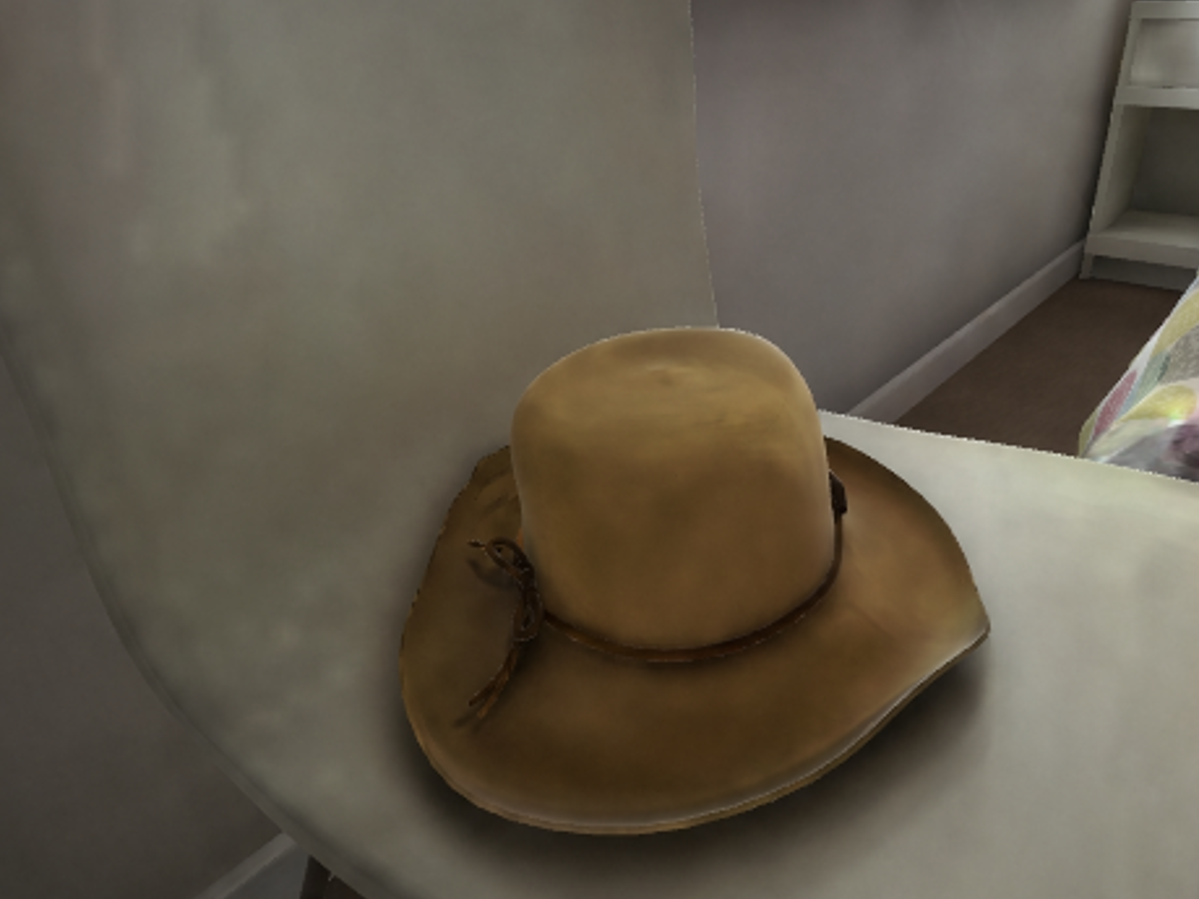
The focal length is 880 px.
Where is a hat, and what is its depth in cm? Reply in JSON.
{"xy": [600, 668], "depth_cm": 37.4}
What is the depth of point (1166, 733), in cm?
38.2
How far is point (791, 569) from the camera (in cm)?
39.8
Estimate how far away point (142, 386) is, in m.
0.357
